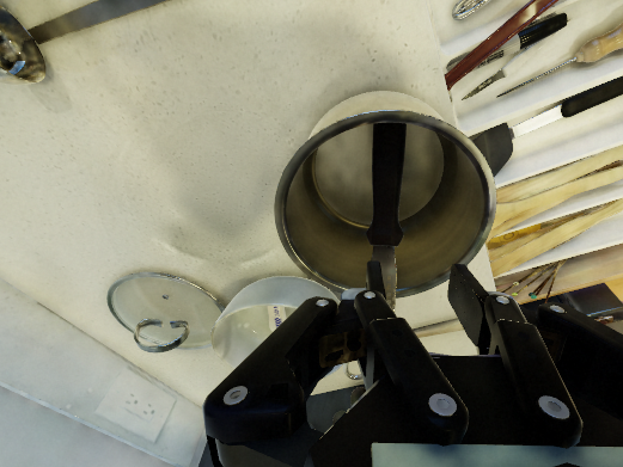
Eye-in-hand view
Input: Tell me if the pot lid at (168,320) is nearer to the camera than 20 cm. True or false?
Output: False.
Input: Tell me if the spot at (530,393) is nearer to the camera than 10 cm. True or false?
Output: True.
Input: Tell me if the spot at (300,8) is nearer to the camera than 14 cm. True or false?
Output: False.
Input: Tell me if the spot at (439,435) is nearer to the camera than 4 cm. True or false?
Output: False.
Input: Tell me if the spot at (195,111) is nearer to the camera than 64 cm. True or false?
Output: True.
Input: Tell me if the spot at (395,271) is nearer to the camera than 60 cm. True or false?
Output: True.
